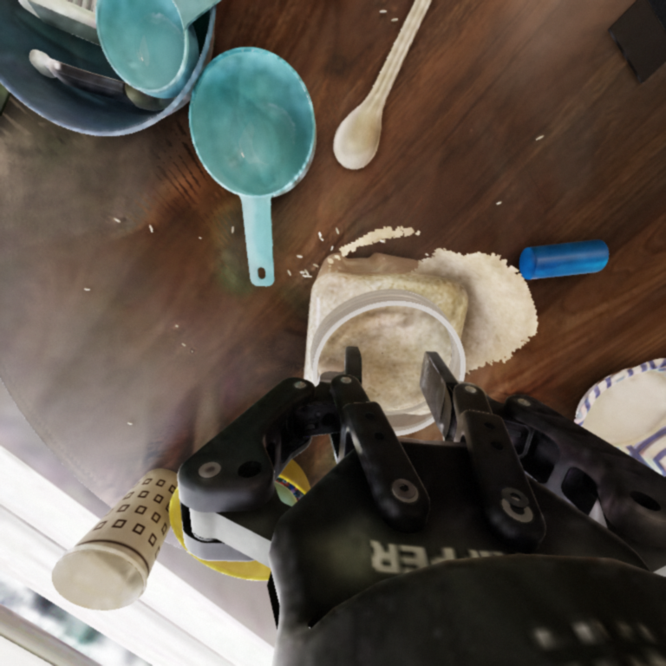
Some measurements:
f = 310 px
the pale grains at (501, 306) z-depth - 17.9 cm
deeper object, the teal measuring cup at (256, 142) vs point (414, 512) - the teal measuring cup at (256, 142)
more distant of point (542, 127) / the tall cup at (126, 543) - the tall cup at (126, 543)
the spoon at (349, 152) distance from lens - 27.0 cm
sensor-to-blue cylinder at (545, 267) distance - 27.0 cm
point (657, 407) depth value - 34.4 cm
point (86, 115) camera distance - 23.3 cm
